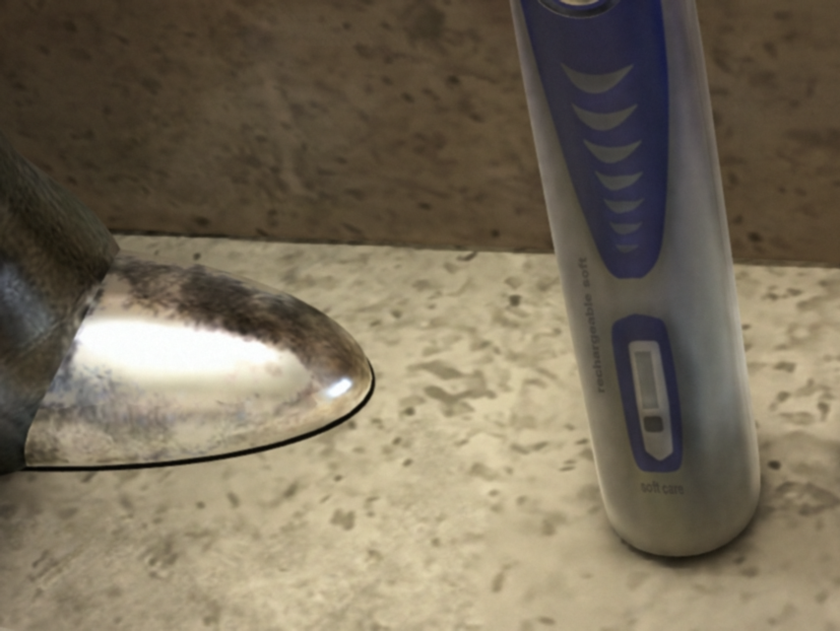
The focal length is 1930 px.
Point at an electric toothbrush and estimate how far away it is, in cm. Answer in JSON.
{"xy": [600, 65], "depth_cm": 26.1}
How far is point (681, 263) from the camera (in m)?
0.286
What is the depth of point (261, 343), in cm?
36.5
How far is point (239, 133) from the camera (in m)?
0.390
